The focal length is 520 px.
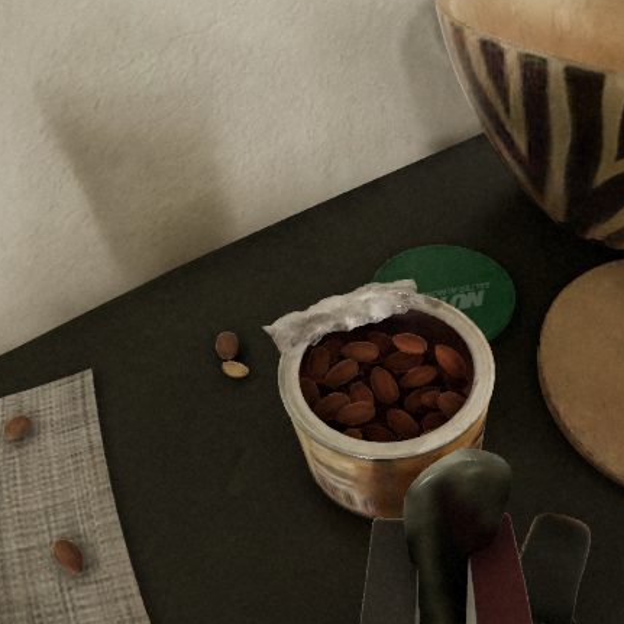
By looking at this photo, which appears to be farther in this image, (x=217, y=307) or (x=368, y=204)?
(x=368, y=204)

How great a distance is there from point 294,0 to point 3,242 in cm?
23.7

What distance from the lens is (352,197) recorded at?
40.3cm

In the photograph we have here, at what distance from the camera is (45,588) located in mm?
208

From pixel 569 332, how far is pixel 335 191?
0.21 m

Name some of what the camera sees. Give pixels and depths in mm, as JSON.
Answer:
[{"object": "spoon", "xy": [464, 503], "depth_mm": 65}]

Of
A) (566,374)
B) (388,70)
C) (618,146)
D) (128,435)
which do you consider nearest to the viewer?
(618,146)

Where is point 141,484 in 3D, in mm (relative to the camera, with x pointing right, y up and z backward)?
(-87, -88, -249)

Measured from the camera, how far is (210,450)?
26.0 centimetres

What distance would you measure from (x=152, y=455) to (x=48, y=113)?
0.19 m

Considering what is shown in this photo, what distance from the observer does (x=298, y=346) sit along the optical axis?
0.22 metres

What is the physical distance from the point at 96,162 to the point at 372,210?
20.3 centimetres

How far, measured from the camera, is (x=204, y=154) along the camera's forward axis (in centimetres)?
32.6

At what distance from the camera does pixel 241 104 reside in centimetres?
31.8

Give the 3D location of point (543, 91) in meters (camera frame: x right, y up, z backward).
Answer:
(0.108, 0.102, -0.212)

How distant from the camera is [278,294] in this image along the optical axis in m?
0.34

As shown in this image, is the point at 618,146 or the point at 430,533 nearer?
the point at 430,533

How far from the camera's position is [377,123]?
1.264 ft
